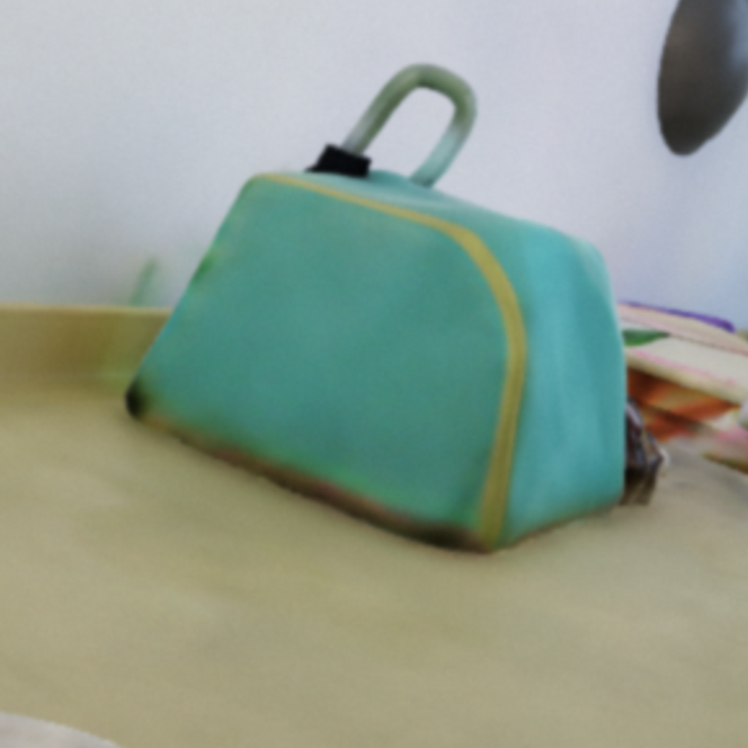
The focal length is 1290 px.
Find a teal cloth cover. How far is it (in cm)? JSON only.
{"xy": [429, 318], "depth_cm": 66.1}
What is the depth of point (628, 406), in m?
0.816
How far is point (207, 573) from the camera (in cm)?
54.9
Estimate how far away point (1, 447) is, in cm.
64.7
